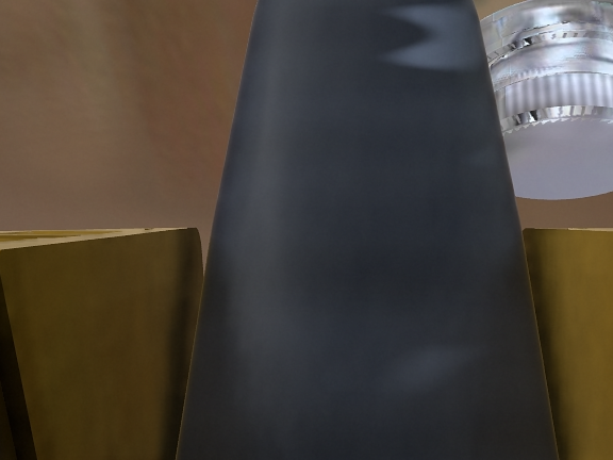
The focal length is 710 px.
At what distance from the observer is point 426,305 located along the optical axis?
2.98 inches

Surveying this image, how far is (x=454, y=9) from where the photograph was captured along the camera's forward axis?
0.309 ft

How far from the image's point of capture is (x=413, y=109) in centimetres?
8.6

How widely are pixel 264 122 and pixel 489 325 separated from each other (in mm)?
35

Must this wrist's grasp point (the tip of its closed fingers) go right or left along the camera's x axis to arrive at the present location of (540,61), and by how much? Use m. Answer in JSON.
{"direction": "right", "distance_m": 0.060}

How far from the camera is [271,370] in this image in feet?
0.24

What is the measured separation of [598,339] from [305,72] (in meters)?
0.05

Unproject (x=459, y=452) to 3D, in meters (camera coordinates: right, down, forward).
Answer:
(0.015, 0.022, 0.070)

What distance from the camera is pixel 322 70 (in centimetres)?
8.8

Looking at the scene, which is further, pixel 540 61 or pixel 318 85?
pixel 540 61

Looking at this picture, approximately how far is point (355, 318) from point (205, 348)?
1.6cm

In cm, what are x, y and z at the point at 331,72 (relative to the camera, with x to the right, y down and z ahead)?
(0.3, -2.0, 8.8)

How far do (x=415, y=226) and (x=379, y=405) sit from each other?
0.067ft

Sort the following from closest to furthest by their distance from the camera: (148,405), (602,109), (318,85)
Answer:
(148,405) < (318,85) < (602,109)

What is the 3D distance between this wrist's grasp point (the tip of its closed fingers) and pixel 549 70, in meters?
0.13

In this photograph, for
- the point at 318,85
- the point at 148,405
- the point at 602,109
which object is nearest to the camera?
the point at 148,405

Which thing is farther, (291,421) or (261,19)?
(261,19)

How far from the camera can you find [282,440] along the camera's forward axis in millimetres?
70

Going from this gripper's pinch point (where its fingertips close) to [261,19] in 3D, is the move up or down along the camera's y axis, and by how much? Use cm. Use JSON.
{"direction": "up", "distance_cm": 3.2}

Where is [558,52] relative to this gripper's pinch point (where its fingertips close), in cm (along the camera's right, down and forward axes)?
(6.5, -5.6, 10.4)

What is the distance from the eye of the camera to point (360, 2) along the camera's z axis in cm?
9.3

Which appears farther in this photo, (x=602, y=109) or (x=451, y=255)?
(x=602, y=109)

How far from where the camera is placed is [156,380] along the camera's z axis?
0.07 m

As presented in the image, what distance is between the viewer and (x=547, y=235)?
0.08m

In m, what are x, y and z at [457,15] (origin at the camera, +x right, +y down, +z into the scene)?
(0.020, -0.029, 0.094)
